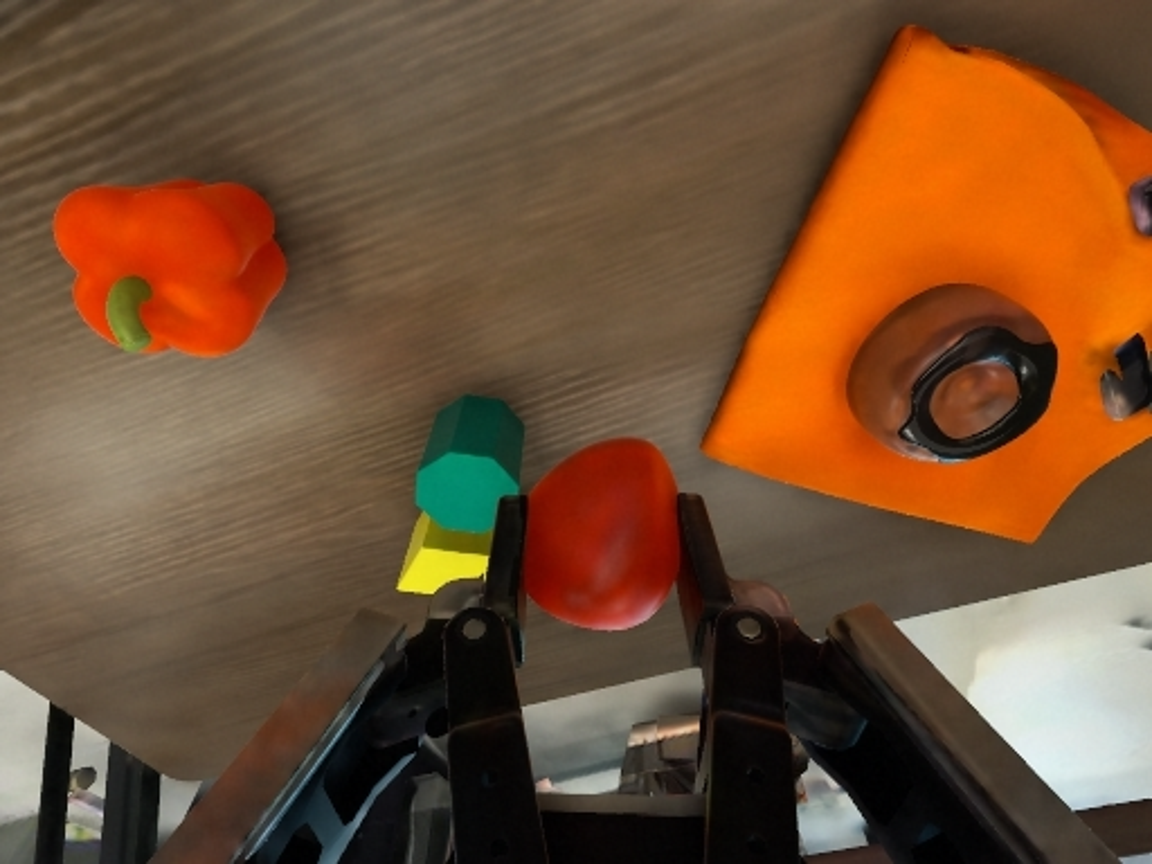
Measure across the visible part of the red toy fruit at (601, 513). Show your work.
True size ≈ 4.4 cm
Edge pixels: (601, 441), (601, 629)
Size in pixels = 629 − 441 = 188 px
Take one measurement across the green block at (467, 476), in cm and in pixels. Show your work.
True size ≈ 5.3 cm
Edge pixels: (461, 530), (478, 396)
Size in pixels = √((478 − 461)² + (530 − 396)²) = 135 px
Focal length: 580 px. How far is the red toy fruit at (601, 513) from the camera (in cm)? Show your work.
Depth = focal length × true size ÷ size in pixels = 580 × 4.4 ÷ 188 = 13.6 cm
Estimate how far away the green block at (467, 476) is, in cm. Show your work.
Depth = focal length × true size ÷ size in pixels = 580 × 5.3 ÷ 135 = 22.8 cm
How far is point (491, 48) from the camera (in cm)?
17.1
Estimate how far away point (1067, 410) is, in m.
0.23
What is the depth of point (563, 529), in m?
0.13
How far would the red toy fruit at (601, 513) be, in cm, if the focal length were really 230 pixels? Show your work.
Depth = focal length × true size ÷ size in pixels = 230 × 4.4 ÷ 188 = 5.4 cm
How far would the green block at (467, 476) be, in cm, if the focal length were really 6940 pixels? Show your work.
Depth = focal length × true size ÷ size in pixels = 6940 × 5.3 ÷ 135 = 272.5 cm
